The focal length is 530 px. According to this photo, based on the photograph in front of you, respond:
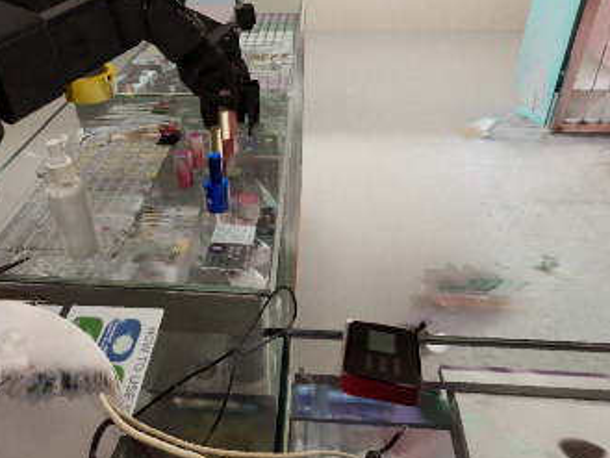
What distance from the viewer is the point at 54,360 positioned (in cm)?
40.9

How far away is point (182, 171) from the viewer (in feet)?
2.436

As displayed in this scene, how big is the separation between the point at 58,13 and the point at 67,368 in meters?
0.419

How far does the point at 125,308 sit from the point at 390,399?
0.947 feet

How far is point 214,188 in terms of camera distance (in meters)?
0.688

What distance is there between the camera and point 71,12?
0.608 meters

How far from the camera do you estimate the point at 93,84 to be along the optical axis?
98.6cm

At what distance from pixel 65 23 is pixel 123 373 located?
1.337 ft

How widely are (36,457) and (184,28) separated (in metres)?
0.535

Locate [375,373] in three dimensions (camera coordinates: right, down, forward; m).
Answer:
(0.057, 0.125, 0.474)

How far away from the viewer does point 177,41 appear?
27.37 inches

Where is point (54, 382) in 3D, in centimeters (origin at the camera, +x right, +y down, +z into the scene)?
(-19.6, 11.8, 39.7)

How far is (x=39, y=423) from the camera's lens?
37.8 cm

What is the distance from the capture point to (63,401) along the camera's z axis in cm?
39.6
